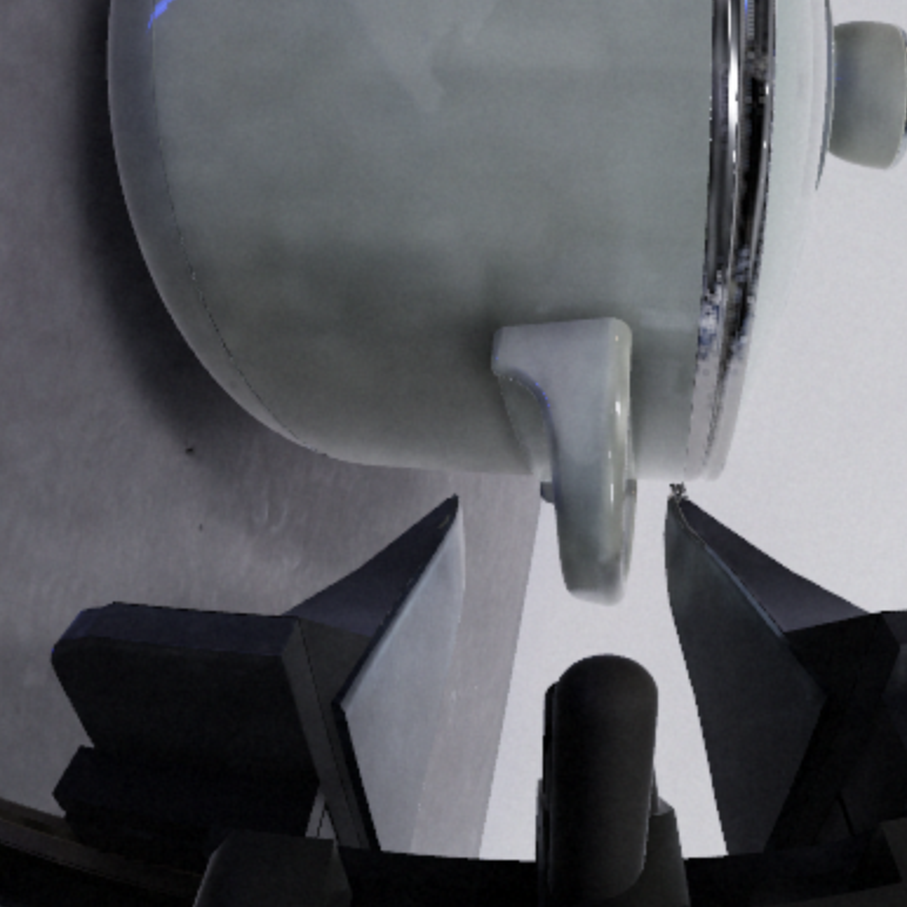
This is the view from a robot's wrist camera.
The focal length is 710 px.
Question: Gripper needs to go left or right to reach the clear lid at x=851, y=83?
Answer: right

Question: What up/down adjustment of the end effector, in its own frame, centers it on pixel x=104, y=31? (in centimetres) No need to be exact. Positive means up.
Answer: 10

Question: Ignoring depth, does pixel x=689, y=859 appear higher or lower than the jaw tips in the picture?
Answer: Lower

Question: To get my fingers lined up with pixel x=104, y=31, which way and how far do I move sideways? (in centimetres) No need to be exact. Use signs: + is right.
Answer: -11

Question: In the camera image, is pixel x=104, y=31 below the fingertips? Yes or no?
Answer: No

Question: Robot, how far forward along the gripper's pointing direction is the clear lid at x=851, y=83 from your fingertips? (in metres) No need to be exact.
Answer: 0.07

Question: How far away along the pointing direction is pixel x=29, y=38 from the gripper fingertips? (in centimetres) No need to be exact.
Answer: 1

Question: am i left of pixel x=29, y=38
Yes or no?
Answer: No

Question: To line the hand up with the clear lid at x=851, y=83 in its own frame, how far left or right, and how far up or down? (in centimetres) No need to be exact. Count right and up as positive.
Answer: 8, 9

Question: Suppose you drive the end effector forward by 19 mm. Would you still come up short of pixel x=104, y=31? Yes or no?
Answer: Yes

